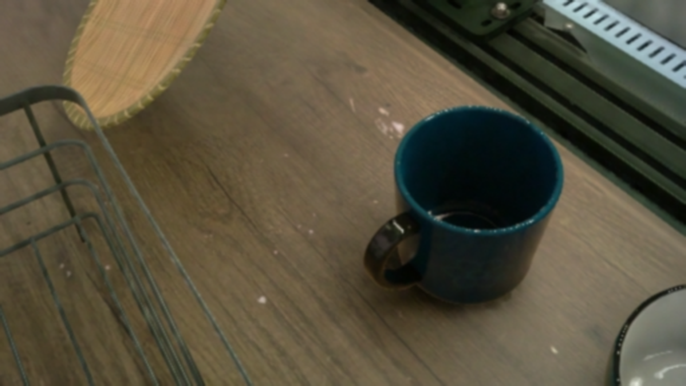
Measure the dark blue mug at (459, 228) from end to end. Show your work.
Real span: about 11.7 cm
Endpoints: (438, 298), (498, 108)
Span in pixels = sqrt((498 - 438)^2 + (298 - 108)^2) = 199 px
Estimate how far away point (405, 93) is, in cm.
53.3
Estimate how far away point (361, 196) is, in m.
0.47
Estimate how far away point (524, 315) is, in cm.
41.3
